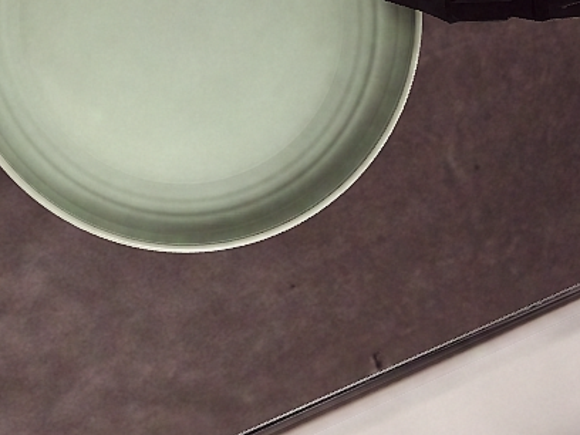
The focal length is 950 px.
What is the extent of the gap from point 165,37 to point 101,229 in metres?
0.090

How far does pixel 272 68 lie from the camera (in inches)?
16.43

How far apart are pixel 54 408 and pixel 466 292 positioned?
22.5 centimetres

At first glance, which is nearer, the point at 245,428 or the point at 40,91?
the point at 40,91

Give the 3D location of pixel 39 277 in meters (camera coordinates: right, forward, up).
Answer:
(-0.127, 0.472, -0.031)

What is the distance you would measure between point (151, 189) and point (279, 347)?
0.133m

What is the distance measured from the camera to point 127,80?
1.329 ft

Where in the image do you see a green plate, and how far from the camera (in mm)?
(90, 64), 402 mm

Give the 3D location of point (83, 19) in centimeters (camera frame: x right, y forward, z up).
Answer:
(-8.9, 40.0, 8.6)

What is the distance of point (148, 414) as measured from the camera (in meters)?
0.486

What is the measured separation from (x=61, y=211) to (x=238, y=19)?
11.5 cm

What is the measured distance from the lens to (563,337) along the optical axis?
52.7 centimetres

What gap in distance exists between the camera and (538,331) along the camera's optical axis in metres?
0.524

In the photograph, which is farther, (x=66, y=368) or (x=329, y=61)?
(x=66, y=368)

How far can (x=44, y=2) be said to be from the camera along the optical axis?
39.7 centimetres

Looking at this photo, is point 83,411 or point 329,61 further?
point 83,411

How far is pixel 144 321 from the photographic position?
0.484m

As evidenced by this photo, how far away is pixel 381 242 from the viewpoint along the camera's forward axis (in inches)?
20.10
